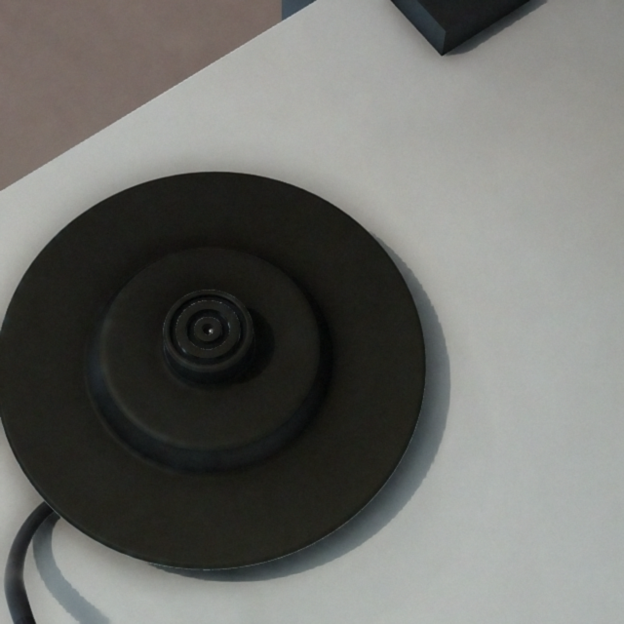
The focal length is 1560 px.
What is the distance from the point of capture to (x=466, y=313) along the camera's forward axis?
1.887 feet

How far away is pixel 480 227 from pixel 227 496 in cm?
14.7

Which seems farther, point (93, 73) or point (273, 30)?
point (93, 73)

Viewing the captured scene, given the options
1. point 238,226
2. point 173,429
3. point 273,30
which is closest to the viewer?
point 173,429

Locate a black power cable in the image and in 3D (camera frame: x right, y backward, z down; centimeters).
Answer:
(27,529), at (-9.6, -52.7, 7.4)

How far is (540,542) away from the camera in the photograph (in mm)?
539

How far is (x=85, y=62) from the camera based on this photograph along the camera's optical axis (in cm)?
151.0

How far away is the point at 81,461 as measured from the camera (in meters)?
0.53

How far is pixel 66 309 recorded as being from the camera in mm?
553

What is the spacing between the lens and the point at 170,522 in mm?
521

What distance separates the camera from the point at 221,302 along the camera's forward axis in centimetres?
53.1

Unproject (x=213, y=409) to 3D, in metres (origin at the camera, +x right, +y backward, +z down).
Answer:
(-0.034, -0.527, 0.033)

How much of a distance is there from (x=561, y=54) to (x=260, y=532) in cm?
23.6

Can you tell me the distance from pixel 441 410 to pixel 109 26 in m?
1.05

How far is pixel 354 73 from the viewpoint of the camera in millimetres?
618

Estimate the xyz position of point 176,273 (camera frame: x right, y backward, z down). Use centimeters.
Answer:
(-4.8, -54.8, -1.4)

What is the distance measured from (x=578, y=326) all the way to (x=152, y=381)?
16.0cm
